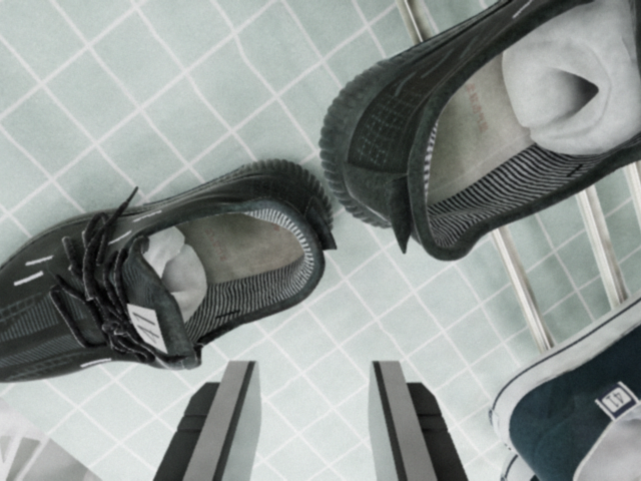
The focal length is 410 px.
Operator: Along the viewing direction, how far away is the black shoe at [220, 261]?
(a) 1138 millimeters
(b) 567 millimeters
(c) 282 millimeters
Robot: (c) 282 millimeters
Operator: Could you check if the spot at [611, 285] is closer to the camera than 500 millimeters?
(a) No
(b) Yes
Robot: (b) Yes
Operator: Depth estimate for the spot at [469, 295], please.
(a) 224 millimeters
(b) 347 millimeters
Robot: (b) 347 millimeters
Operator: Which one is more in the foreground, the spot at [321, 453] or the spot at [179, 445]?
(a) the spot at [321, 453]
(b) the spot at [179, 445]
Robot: (b) the spot at [179, 445]
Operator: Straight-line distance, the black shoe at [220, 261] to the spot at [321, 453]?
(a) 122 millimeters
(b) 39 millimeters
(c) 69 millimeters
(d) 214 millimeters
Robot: (d) 214 millimeters
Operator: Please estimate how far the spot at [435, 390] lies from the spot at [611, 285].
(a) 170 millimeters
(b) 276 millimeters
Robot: (a) 170 millimeters
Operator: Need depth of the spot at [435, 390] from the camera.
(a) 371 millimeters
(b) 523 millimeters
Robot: (a) 371 millimeters
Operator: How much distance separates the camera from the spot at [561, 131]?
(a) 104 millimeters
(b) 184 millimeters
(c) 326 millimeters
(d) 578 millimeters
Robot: (b) 184 millimeters
